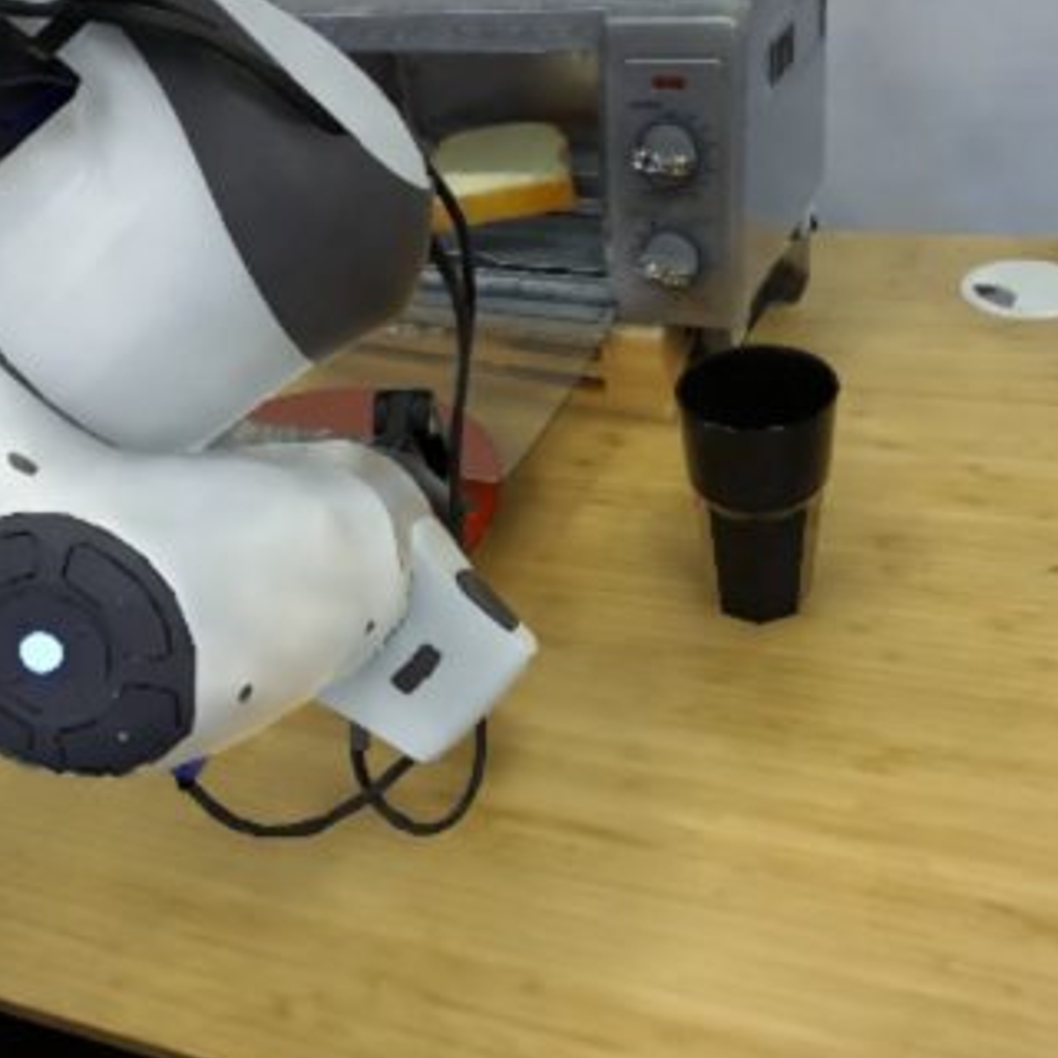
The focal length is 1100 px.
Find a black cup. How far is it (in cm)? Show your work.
Position in the image: (758, 576)
Edges: (757, 344), (757, 624)
Size in the image = 624 - 344 = 280 px
Actual size ≈ 14.2 cm
Distance = focal length * actual size / size in the image = 1100 * 14.2 / 280 = 55.8 cm
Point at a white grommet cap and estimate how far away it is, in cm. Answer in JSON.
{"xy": [1029, 292], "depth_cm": 80.5}
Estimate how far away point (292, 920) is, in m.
0.47
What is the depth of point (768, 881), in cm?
45.7
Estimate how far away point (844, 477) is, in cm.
66.3
